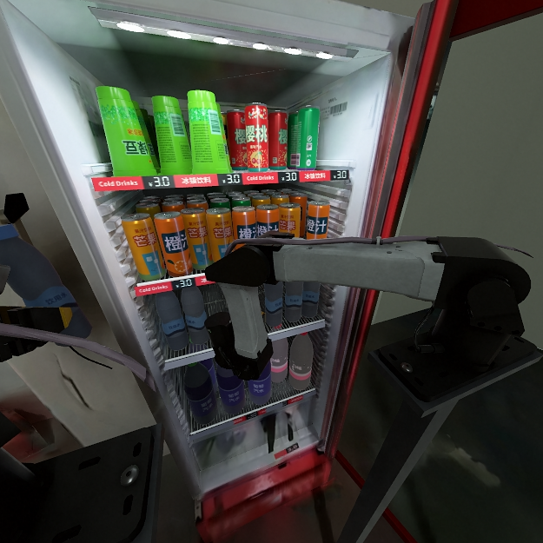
In camera coordinates, the green container at pixel column 130, row 150 has a depth of forty centimetres.
Seen from the camera, the spot at pixel column 230, row 199 lies at a depth of sixty-five centimetres.
The depth of the purple drink bottle at pixel column 200, row 388 is sixty-eight centimetres.
